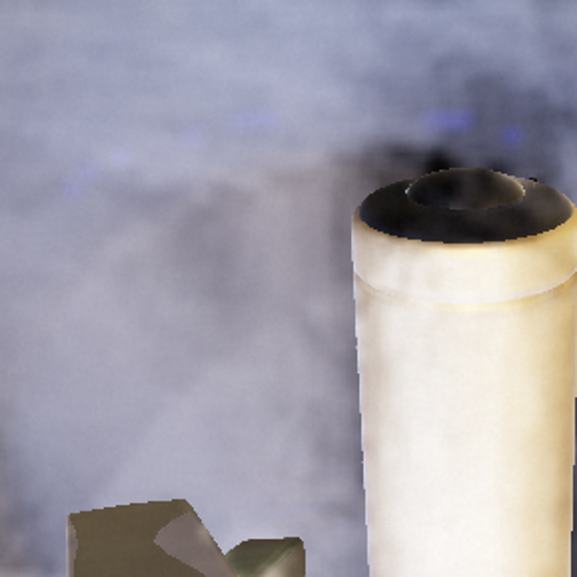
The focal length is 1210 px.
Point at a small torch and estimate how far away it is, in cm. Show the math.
Pixel: (508, 364)
Endpoints: (361, 433), (574, 433)
Apparent span = 574 − 361 = 213 px
Actual span ≈ 2.3 cm
Depth = focal length × actual span / apparent span = 1210 × 2.3 / 213 = 13.1 cm
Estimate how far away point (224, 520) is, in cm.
15.4
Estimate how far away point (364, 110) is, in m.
0.131
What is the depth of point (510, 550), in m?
0.129
